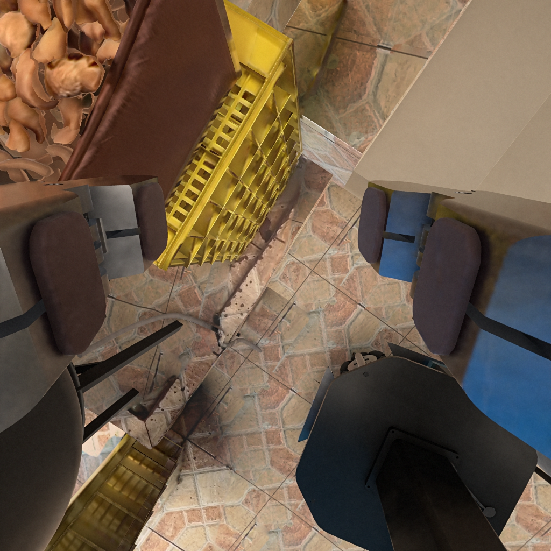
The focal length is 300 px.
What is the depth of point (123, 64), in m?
0.221
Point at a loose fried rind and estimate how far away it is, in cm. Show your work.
Pixel: (64, 78)
Edge pixels: (43, 81), (102, 66)
Span in pixels = sqrt((102 - 43)**2 + (81 - 66)**2) = 61 px
Physical span ~ 5.5 cm
Depth = focal length * physical span / span in pixels = 300 * 5.5 / 61 = 27.0 cm
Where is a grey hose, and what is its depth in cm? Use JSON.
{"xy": [108, 339], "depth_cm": 72.8}
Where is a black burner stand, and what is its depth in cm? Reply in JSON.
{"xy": [80, 382], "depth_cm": 51.2}
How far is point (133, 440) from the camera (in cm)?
97.8
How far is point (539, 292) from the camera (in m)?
0.046
